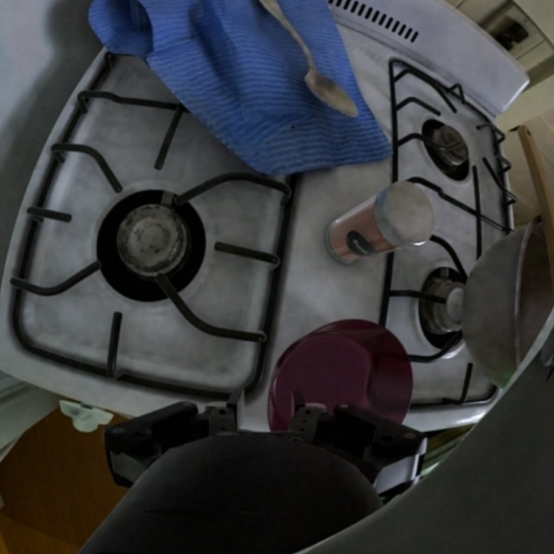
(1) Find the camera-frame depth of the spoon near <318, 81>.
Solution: ~22.3 centimetres
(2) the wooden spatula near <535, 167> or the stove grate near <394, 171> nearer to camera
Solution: the wooden spatula
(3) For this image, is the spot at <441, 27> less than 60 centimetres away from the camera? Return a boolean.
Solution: true
